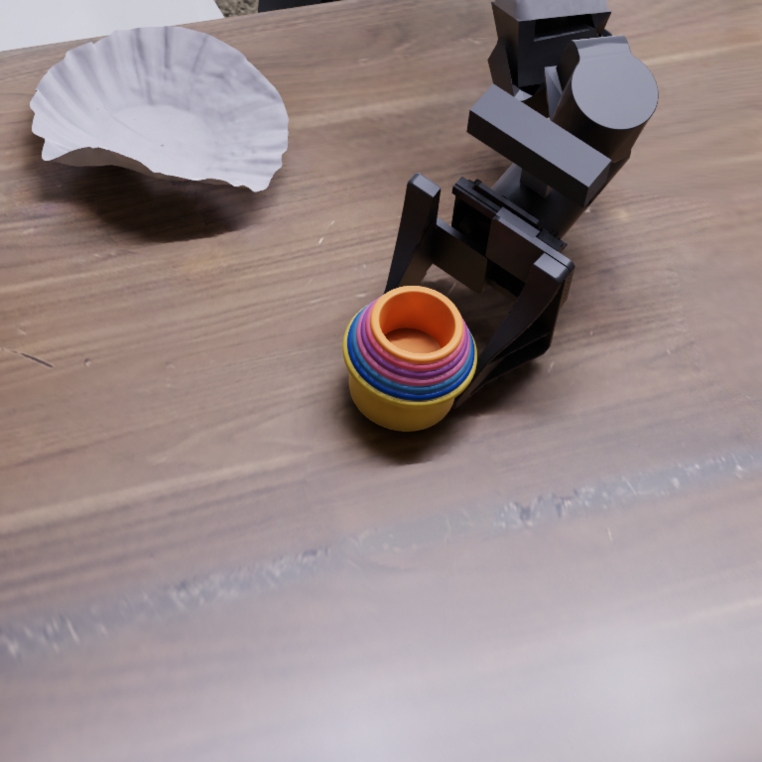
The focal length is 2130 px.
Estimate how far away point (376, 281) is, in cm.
145.6
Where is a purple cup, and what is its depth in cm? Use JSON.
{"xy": [397, 370], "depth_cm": 133.0}
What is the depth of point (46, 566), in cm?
129.5
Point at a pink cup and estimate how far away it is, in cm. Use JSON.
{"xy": [370, 335], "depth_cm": 133.7}
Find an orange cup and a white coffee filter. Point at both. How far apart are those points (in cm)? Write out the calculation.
Orange cup: at (405, 319), depth ≈ 137.6 cm
White coffee filter: at (197, 91), depth ≈ 152.3 cm
Offset in the image plane ≈ 22.2 cm
Depth offset = 152.3 - 137.6 = 14.7 cm
Straight-line distance = sqrt(offset in the image plane^2 + depth offset^2) = sqrt(22.2^2 + 14.7^2) = 26.6 cm
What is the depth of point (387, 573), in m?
1.318
